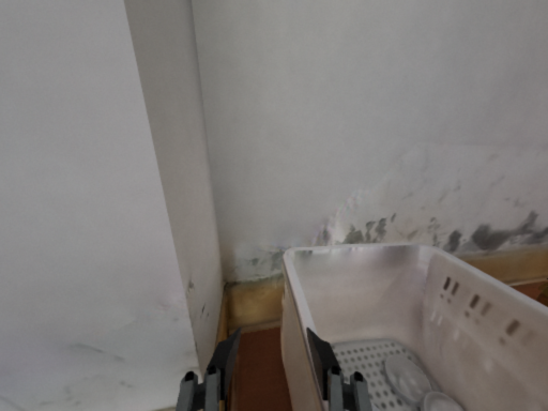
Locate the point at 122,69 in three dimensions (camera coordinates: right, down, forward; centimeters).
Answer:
(-11.5, -10.4, 13.6)

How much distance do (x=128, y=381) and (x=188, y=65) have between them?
1.477ft

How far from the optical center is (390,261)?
16.55 inches

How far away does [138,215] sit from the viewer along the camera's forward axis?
17.3 cm

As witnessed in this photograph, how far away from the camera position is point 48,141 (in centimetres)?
14.3

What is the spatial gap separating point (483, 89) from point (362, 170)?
1.165ft

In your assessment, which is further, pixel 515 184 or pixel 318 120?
pixel 515 184

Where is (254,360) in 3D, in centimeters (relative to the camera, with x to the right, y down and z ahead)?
(-5.0, 38.7, 44.9)

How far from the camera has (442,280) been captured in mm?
385

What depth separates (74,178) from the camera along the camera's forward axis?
0.154 metres

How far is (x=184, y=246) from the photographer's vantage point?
217 millimetres

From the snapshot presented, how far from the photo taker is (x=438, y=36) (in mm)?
385

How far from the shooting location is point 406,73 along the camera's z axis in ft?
1.308

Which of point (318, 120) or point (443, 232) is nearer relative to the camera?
point (318, 120)

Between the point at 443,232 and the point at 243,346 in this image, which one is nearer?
the point at 243,346

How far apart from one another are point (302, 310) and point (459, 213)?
2.190 feet

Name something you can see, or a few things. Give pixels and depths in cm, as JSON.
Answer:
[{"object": "lid", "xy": [414, 381], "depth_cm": 39.7}]

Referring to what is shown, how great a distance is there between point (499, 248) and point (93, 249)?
3.722 ft
